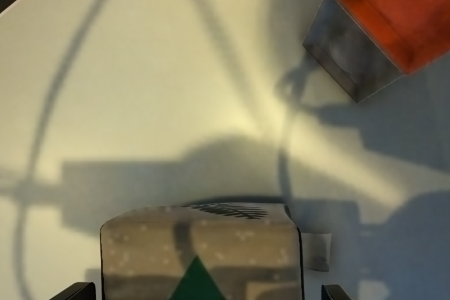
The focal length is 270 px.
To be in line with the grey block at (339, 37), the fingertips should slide 0.065 metres right.
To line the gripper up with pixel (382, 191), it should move 0.106 metres right and 0.037 metres up.
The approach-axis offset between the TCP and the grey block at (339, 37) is 0.037 metres.
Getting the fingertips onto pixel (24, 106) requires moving 0.129 metres left, 0.092 metres up and 0.066 metres forward.
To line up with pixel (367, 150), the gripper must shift right.
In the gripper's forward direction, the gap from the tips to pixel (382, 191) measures 0.067 metres.
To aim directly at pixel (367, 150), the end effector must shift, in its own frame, up.
